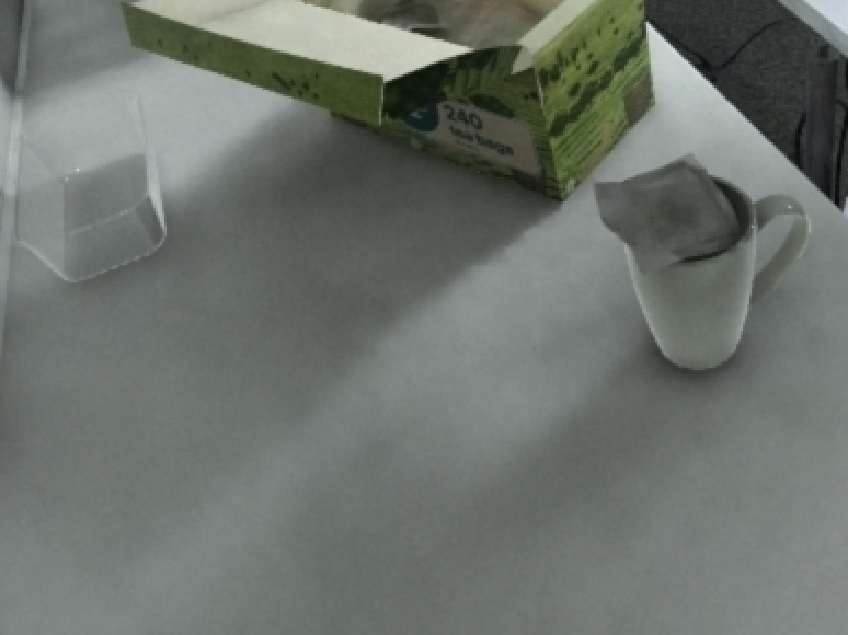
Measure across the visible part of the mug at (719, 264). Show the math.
True size ≈ 10.6 cm
Edge pixels: (648, 323), (798, 201)
Size in pixels = sqrt((798 - 648)^2 + (323 - 201)^2) = 193 px
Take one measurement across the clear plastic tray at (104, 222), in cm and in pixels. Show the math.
True size ≈ 11.9 cm
Edge pixels: (8, 205), (157, 172)
Size in pixels = sqrt((157 - 8)^2 + (205 - 172)^2) = 153 px
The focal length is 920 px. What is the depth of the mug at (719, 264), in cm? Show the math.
Distance = focal length * true size / size in pixels = 920 * 10.6 / 193 = 50.5 cm
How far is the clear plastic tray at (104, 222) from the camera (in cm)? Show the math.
Distance = focal length * true size / size in pixels = 920 * 11.9 / 153 = 71.6 cm
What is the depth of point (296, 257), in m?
0.681
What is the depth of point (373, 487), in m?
0.525
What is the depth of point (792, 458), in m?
0.490
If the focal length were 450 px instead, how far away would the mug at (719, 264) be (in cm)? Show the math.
Distance = focal length * true size / size in pixels = 450 * 10.6 / 193 = 24.7 cm
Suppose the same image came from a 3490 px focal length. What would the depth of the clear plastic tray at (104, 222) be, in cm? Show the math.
Distance = focal length * true size / size in pixels = 3490 * 11.9 / 153 = 271.4 cm
